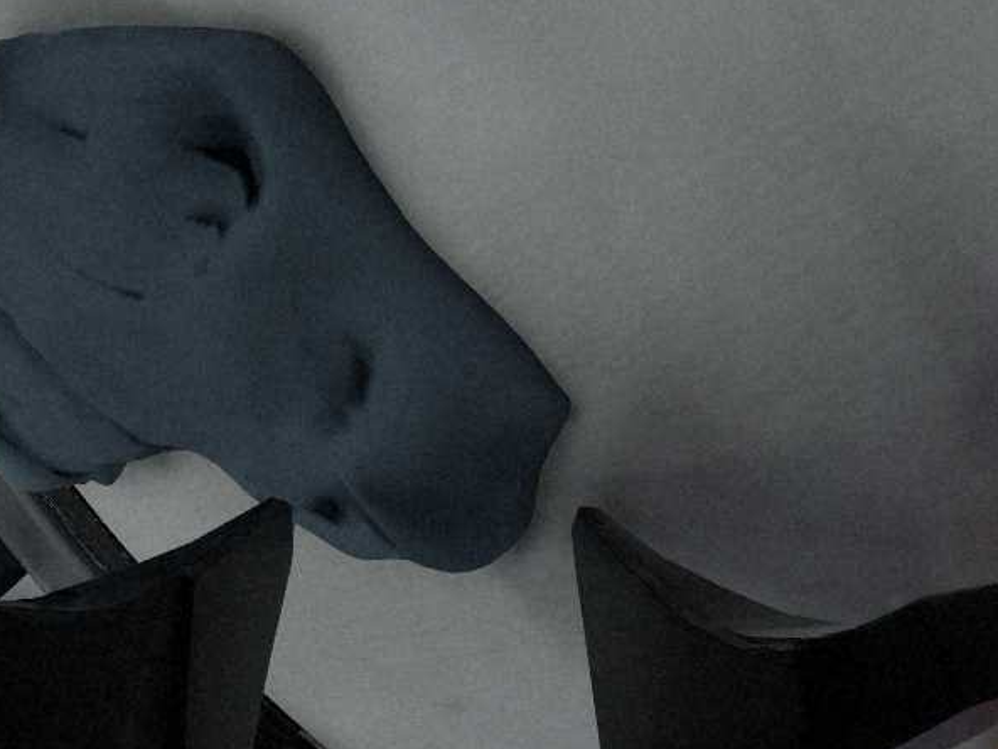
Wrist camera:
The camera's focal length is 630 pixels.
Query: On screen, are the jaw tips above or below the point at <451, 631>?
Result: above
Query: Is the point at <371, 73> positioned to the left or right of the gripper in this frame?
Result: left
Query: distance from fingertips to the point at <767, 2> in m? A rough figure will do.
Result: 0.12 meters
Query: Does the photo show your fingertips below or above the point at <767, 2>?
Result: below
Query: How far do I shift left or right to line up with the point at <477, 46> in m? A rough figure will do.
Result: 0.01 meters to the right
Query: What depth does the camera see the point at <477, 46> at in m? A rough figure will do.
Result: 0.11 meters
